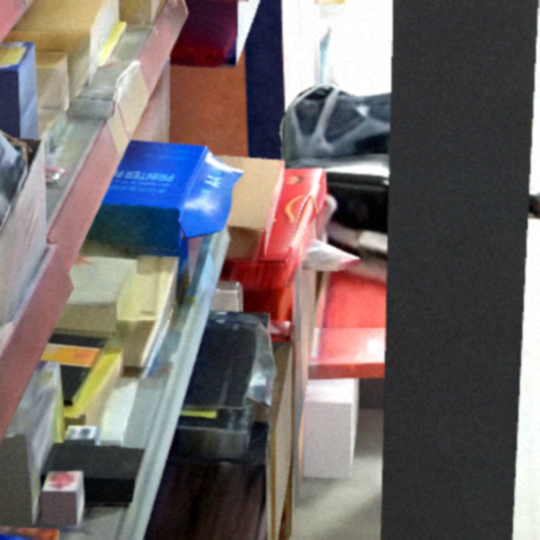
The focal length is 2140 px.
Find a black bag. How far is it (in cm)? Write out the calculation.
Position in the image: (309, 116)
Opposite edges: (333, 83), (339, 157)
Apparent size = sqrt((339 - 333)^2 + (157 - 83)^2) = 74 px
Physical size ≈ 11.8 cm
Depth = focal length * physical size / apparent size = 2140 * 11.8 / 74 = 341.2 cm
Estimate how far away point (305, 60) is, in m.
4.206
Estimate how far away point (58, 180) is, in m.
1.974
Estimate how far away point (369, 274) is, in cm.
323.3
